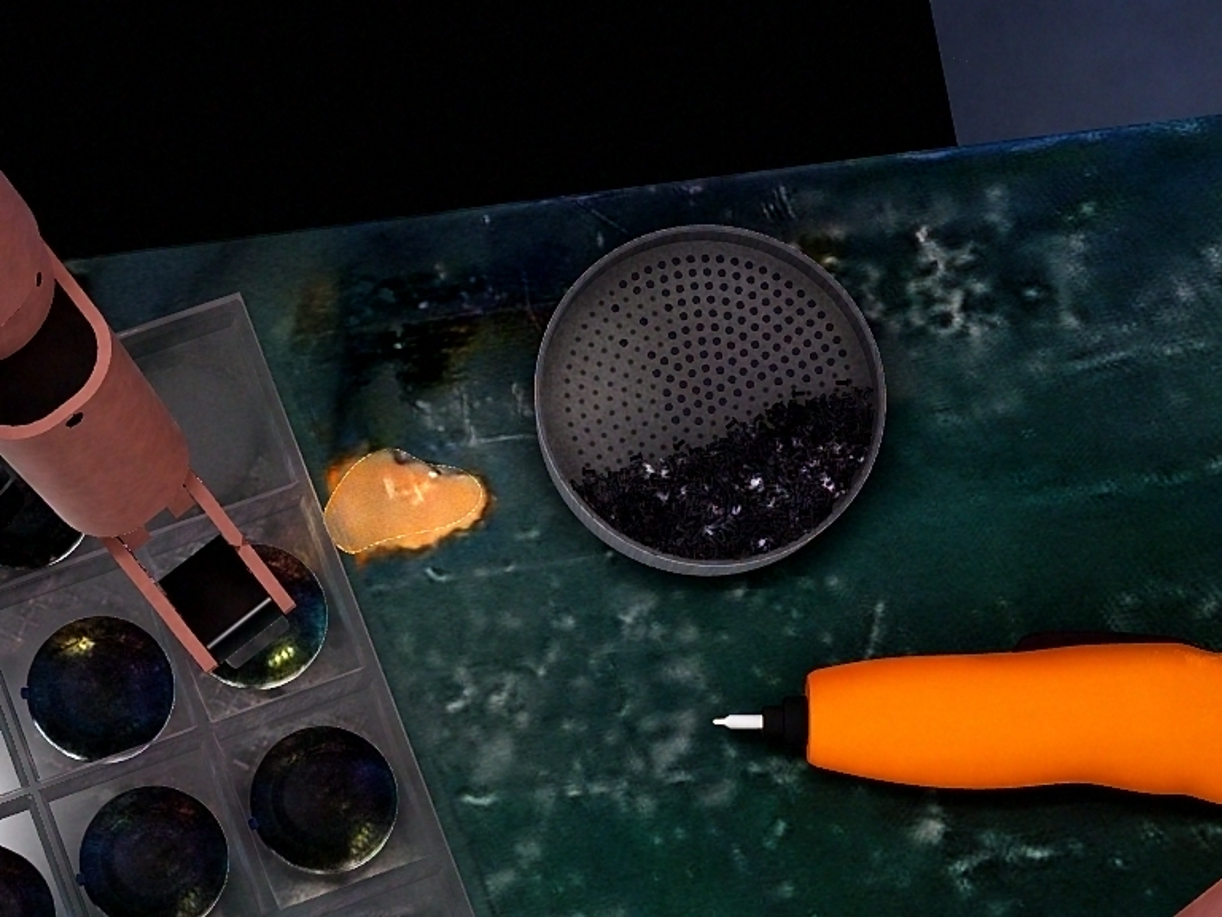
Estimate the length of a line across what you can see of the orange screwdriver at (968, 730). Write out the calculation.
True size: about 4.1 cm
Opposite edges: (965, 787), (973, 654)
Size in pixels = sqrt((973 - 965)^2 + (787 - 654)^2) = 133 px
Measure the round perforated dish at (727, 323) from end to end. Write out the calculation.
True size: about 11.1 cm
Opposite edges: (534, 400), (886, 400)
Size in pixels = 886 - 534 = 352 px
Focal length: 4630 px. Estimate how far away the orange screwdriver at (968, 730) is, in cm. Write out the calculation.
Depth = focal length * true size / size in pixels = 4630 * 4.1 / 133 = 142.7 cm
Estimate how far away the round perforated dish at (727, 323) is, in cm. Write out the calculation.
Depth = focal length * true size / size in pixels = 4630 * 11.1 / 352 = 146.0 cm
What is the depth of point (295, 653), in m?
1.428
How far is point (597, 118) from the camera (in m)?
1.885
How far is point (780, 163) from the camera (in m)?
1.887
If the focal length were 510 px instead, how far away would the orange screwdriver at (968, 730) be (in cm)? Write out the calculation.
Depth = focal length * true size / size in pixels = 510 * 4.1 / 133 = 15.7 cm
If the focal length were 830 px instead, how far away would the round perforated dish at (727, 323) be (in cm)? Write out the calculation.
Depth = focal length * true size / size in pixels = 830 * 11.1 / 352 = 26.2 cm
